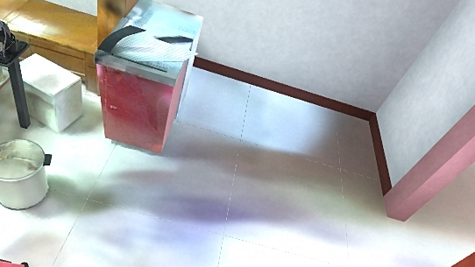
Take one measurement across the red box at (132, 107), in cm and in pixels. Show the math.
Actual size ~ 48.6 cm
Opposite edges: (101, 109), (177, 106)
Size in the image = sqrt((177 - 101)**2 + (109 - 106)**2) = 76 px
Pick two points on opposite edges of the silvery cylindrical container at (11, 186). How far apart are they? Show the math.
Actual size ~ 37.2 cm
Opposite edges: (12, 210), (20, 139)
Size in the image = sqrt((20 - 12)**2 + (210 - 139)**2) = 71 px
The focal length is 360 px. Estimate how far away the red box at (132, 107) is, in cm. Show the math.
Depth = focal length * actual size / size in the image = 360 * 48.6 / 76 = 230.2 cm
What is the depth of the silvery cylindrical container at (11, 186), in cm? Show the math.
Depth = focal length * actual size / size in the image = 360 * 37.2 / 71 = 188.6 cm
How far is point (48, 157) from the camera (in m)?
1.846
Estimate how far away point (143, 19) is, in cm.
218.2
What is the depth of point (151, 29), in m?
2.127
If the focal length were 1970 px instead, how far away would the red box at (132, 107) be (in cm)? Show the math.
Depth = focal length * actual size / size in the image = 1970 * 48.6 / 76 = 1259.8 cm
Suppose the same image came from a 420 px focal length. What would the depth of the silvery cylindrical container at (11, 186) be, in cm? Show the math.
Depth = focal length * actual size / size in the image = 420 * 37.2 / 71 = 220.1 cm
